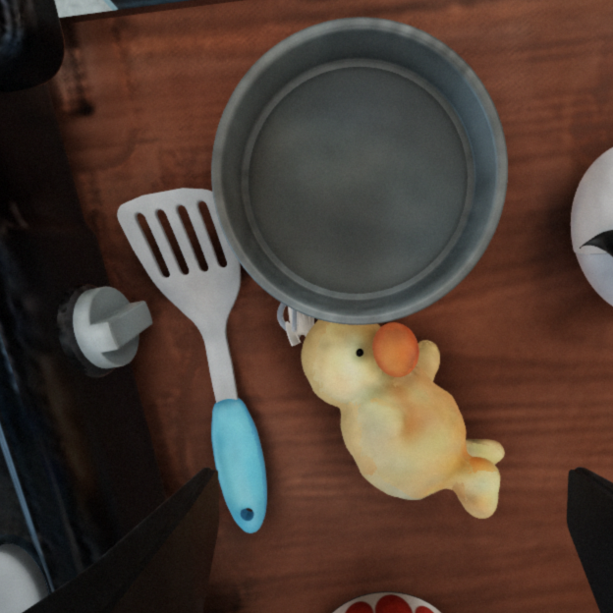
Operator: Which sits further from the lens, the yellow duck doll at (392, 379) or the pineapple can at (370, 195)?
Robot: The more distant is the yellow duck doll.
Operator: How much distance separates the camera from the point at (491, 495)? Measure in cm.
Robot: Looks like 11.3cm.
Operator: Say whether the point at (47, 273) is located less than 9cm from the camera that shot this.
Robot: No.
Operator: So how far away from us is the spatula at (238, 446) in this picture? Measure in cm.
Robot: Estimated at 14.8cm.
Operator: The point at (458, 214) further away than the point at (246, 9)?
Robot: No.
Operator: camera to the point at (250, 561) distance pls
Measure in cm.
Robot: About 16.5cm from the camera.
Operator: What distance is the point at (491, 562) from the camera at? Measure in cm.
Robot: Estimated at 15.7cm.
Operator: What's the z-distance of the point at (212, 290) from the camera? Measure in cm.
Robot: The depth is 14.7cm.
